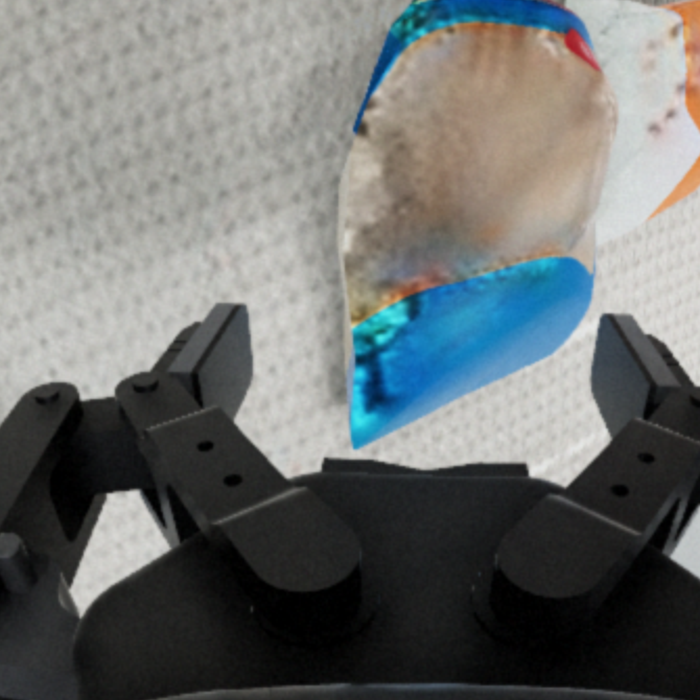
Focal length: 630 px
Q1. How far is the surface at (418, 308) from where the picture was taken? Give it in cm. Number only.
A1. 19.2

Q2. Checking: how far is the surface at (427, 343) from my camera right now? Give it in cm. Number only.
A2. 19.8

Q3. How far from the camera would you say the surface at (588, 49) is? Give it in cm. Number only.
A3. 17.0

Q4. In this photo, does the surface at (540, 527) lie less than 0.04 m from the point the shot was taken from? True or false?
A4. false

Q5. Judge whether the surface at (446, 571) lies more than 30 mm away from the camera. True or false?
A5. true

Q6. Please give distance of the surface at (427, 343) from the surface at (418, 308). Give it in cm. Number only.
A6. 1.3

